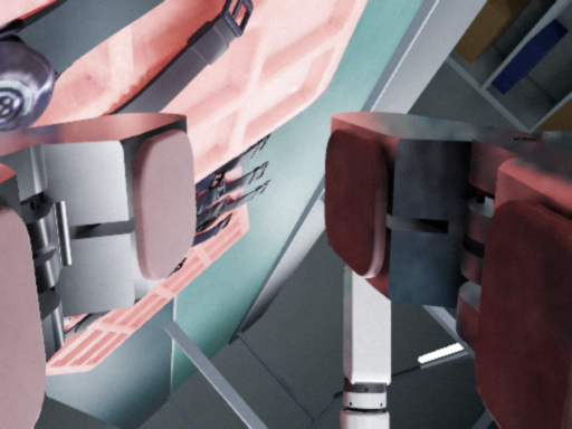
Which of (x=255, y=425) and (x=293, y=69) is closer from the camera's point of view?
(x=293, y=69)

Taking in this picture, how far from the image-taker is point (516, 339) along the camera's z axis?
0.068 meters

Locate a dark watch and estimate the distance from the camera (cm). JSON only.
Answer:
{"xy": [198, 222], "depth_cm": 64.9}

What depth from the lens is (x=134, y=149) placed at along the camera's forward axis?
0.109 meters

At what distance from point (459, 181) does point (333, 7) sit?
0.247m

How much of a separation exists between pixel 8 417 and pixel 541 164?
7.3 cm

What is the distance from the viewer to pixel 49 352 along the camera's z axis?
96mm

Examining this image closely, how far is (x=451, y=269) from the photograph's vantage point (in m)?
0.110

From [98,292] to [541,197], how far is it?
0.262 feet

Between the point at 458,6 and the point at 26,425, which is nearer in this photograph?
the point at 26,425

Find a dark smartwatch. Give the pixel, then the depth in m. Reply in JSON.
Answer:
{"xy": [208, 49], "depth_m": 0.227}

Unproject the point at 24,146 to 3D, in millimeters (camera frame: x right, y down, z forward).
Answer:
(-40, -10, 88)

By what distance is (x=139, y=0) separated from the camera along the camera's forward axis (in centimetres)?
17.6

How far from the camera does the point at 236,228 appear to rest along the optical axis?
33.82 inches

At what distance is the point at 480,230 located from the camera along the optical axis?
95 mm

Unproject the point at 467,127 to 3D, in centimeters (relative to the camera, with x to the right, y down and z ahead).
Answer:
(3.8, -1.8, 12.0)

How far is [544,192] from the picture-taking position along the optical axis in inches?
2.61

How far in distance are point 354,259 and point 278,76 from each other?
220 millimetres

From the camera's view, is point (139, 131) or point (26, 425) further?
point (139, 131)
